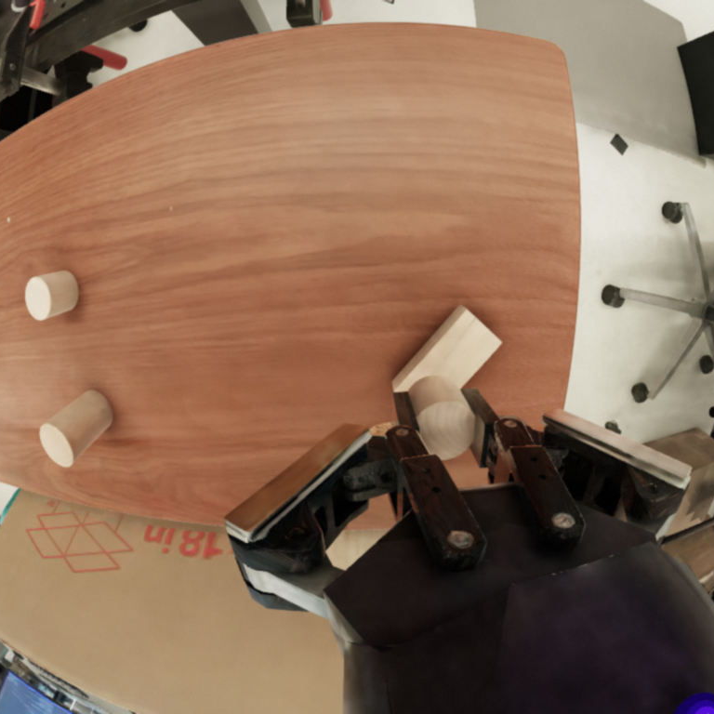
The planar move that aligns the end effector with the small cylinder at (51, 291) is 23 cm to the left and 6 cm up.
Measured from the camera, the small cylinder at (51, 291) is 16 cm away.
